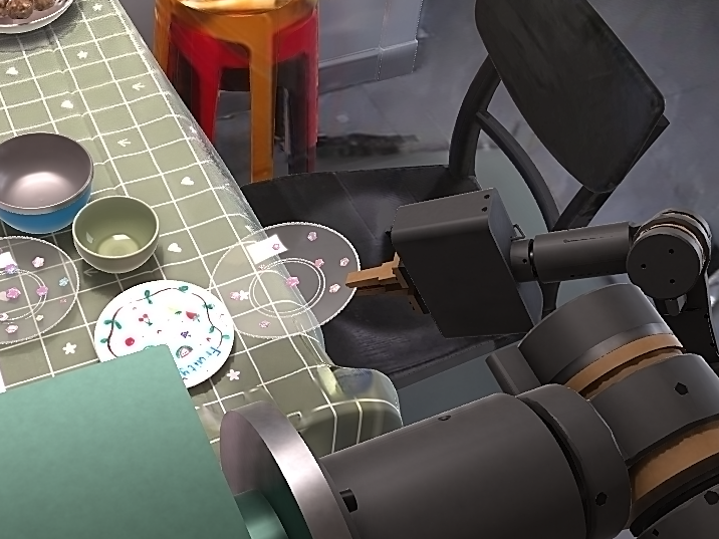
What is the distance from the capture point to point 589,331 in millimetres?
537

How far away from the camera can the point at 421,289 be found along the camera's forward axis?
0.887m

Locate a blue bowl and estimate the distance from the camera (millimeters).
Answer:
[14,181], 1136 millimeters

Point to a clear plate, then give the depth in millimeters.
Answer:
(300, 264), 975 millimeters

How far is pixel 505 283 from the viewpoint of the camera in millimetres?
856

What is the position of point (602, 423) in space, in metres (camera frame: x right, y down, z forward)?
(0.118, 0.075, 0.500)

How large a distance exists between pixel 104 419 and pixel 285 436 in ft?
0.253

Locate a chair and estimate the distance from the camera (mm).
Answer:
[550,68], 1384 mm

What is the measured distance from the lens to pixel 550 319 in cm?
54.8

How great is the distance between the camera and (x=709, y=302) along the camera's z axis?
30.50 inches

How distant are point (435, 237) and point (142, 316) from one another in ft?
1.225

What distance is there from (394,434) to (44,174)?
0.781 metres

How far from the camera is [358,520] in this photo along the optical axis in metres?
0.447

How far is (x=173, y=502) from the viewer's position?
39.0 cm

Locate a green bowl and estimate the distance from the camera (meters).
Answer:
(124, 224), 1.121 meters

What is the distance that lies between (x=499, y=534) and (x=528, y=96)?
41.14 inches

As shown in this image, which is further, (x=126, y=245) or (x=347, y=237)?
(x=347, y=237)

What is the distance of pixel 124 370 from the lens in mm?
426

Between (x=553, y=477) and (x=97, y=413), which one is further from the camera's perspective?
(x=553, y=477)

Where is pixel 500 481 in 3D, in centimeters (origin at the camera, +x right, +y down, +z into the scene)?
(6.5, 9.7, 46.9)

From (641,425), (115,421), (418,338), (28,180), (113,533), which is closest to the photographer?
(113,533)
